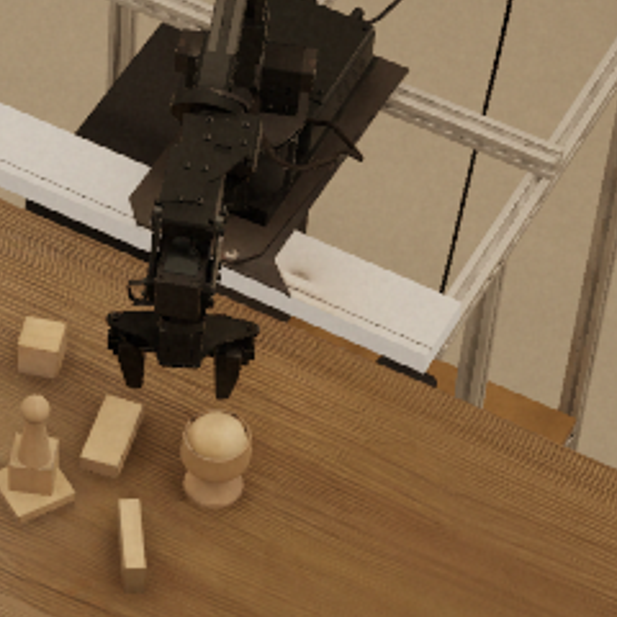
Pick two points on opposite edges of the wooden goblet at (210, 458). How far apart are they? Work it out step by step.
Actual size: about 4.6 cm
Edge pixels: (183, 458), (249, 458)
Size in the image = 249 - 183 = 66 px
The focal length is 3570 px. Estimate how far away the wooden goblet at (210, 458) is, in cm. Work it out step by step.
Distance from the camera = focal length * actual size / size in the image = 3570 * 4.6 / 66 = 248.8 cm
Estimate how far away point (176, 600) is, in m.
2.459
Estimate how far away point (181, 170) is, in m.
2.319
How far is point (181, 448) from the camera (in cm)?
249.1
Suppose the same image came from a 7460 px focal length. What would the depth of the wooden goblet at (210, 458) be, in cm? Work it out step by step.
Distance from the camera = focal length * actual size / size in the image = 7460 * 4.6 / 66 = 519.9 cm
